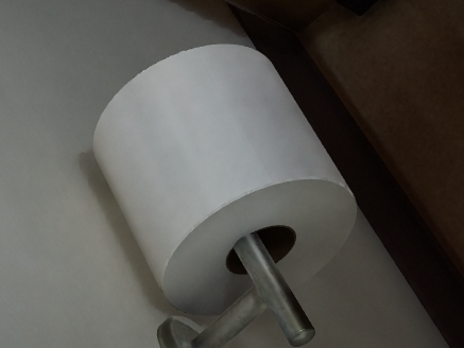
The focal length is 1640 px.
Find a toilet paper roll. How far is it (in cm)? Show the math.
Location: (166, 160)
Edge pixels: (128, 223), (314, 131)
Apparent size = sqrt((314 - 128)**2 + (223 - 131)**2) = 208 px
True size ~ 11.4 cm
Distance = focal length * true size / apparent size = 1640 * 11.4 / 208 = 89.9 cm
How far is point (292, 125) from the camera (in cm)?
89.9
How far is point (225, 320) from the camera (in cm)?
88.4
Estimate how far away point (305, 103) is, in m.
1.406
